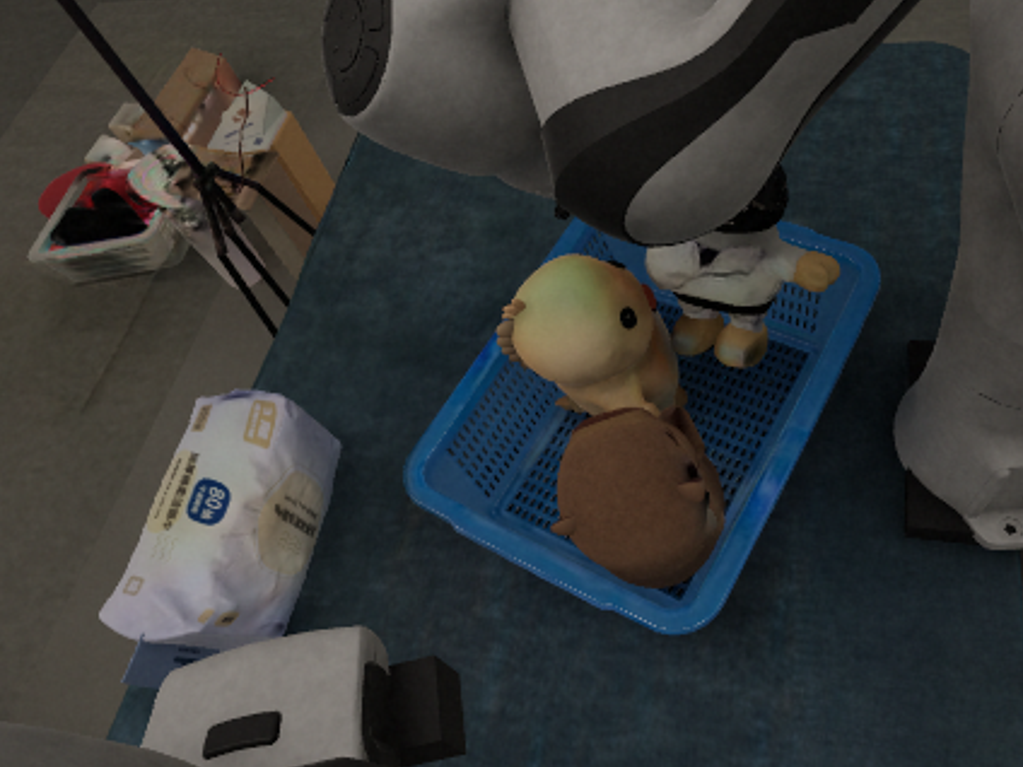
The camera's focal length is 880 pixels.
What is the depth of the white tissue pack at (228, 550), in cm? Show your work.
Physical size ≈ 12.8 cm
Opposite edges: (149, 515), (301, 583)
Size in the image = √((301 - 149)² + (583 - 515)²) = 167 px
Depth = focal length × physical size / size in the image = 880 × 12.8 / 167 = 67.4 cm
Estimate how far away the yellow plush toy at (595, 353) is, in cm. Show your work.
Physical size ≈ 10.2 cm
Opposite edges: (562, 388), (653, 293)
Size in the image = √((653 - 562)² + (388 - 293)²) = 132 px
Depth = focal length × physical size / size in the image = 880 × 10.2 / 132 = 68.0 cm
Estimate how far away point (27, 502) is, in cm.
180.1
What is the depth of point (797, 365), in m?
0.79
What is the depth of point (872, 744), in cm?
61.6
